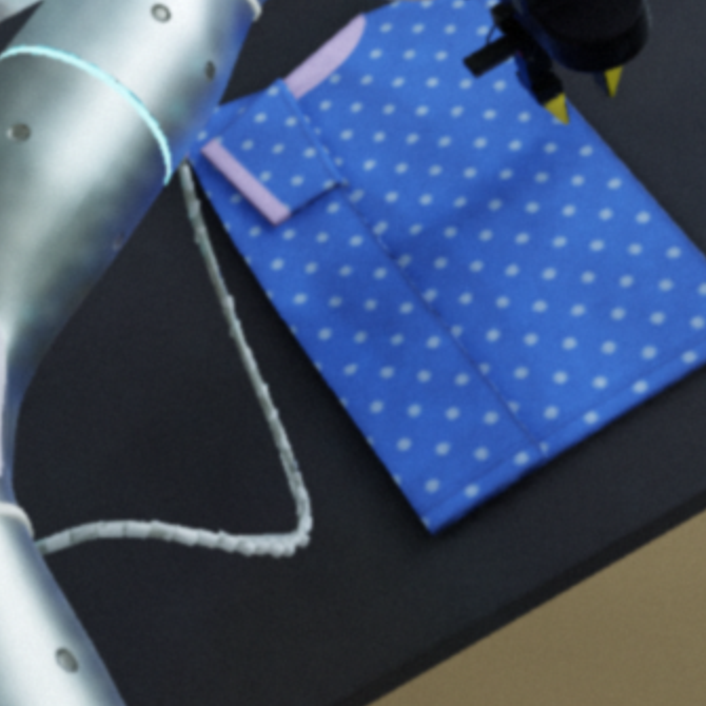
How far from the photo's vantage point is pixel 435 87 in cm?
121.9

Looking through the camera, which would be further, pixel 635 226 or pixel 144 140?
pixel 635 226

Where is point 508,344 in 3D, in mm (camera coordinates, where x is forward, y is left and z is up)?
(1084, -100, 5)

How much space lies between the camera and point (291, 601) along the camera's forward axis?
3.394ft

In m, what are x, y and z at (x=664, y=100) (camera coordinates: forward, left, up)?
(1.162, -0.215, 0.174)

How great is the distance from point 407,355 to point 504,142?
0.595 ft

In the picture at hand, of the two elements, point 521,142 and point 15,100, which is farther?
point 521,142

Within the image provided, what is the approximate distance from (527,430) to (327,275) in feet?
0.631

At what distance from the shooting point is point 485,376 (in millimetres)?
1072

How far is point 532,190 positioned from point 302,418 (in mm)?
220

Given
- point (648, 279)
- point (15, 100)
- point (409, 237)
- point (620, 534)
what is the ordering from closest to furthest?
point (15, 100), point (620, 534), point (648, 279), point (409, 237)

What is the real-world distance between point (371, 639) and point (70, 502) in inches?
9.32

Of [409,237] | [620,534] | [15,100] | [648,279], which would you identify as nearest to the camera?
[15,100]

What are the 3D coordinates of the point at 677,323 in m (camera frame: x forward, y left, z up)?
(1.058, -0.203, 0.018)

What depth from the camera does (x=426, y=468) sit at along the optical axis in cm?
104.7

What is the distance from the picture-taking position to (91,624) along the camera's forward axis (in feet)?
3.493

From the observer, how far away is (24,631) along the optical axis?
59.2cm

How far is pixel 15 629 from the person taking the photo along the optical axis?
1.938 feet

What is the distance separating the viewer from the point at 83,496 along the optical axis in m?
1.119

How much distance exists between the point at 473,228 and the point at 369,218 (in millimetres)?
76

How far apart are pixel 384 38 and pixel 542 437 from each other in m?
0.371

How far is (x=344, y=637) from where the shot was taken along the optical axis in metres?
1.012

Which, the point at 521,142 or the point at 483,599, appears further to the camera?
the point at 521,142
